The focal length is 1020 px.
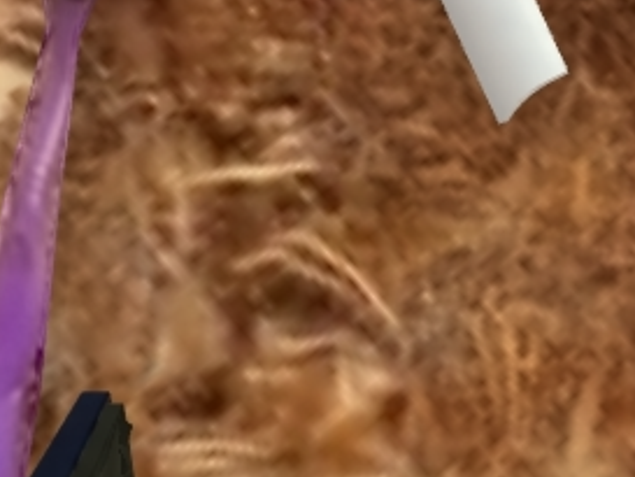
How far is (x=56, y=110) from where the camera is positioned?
198mm

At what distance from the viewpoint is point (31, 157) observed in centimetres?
19.5

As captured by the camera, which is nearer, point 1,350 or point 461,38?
point 1,350

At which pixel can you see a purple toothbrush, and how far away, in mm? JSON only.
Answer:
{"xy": [10, 301], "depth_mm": 189}

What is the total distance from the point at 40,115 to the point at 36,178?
1.2 centimetres

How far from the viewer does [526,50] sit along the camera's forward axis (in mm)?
196

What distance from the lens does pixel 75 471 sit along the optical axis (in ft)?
0.40

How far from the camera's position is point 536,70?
0.639 ft

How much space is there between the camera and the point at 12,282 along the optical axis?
7.46 inches

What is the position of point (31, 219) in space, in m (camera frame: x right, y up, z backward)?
(-0.052, 0.003, -0.193)

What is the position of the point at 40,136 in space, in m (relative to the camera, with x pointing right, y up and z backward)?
(-0.051, 0.019, -0.196)

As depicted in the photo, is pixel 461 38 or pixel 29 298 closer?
pixel 29 298

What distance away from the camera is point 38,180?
195 mm

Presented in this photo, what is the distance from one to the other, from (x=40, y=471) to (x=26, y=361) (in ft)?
0.23

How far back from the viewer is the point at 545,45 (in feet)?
0.64

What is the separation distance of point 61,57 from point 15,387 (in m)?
0.06

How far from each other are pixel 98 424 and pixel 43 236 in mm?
72

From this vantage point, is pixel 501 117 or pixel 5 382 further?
pixel 501 117
